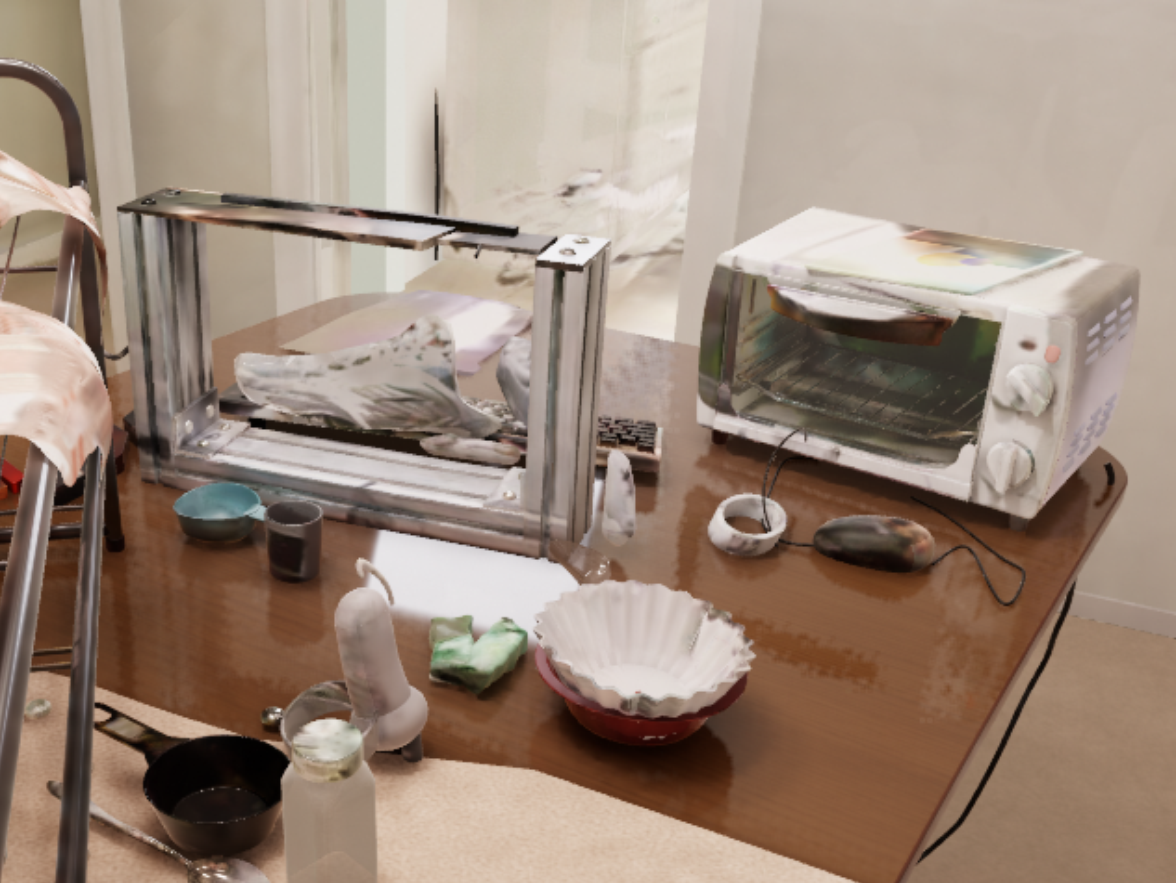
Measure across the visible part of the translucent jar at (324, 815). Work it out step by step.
Actual span ≈ 5.4 cm
Edge pixels: (282, 818), (374, 813)
Span in pixels = √((374 − 282)² + (818 − 813)²) = 92 px
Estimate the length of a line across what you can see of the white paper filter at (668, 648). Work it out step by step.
Actual span ≈ 14.8 cm
Edge pixels: (542, 648), (748, 648)
Span in pixels = 748 − 542 = 206 px
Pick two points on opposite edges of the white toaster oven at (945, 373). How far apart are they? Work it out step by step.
Actual span ≈ 40.0 cm
Edge pixels: (702, 329), (1116, 405)
Span in pixels = √((1116 − 702)² + (405 − 329)²) = 421 px
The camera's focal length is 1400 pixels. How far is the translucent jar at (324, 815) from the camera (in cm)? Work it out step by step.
Depth = focal length × actual span / span in pixels = 1400 × 5.4 / 92 = 82.2 cm
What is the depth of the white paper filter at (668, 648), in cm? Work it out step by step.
Depth = focal length × actual span / span in pixels = 1400 × 14.8 / 206 = 100.6 cm
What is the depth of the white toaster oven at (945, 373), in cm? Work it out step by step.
Depth = focal length × actual span / span in pixels = 1400 × 40.0 / 421 = 133.0 cm
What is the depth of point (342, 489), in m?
1.263
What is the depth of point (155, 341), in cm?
126.8
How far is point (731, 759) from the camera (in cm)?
97.7
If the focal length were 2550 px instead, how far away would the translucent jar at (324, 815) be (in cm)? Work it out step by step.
Depth = focal length × actual span / span in pixels = 2550 × 5.4 / 92 = 149.7 cm
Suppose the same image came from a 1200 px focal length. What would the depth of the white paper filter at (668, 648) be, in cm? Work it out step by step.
Depth = focal length × actual span / span in pixels = 1200 × 14.8 / 206 = 86.2 cm
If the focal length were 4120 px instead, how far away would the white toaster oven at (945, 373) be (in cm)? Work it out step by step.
Depth = focal length × actual span / span in pixels = 4120 × 40.0 / 421 = 391.4 cm
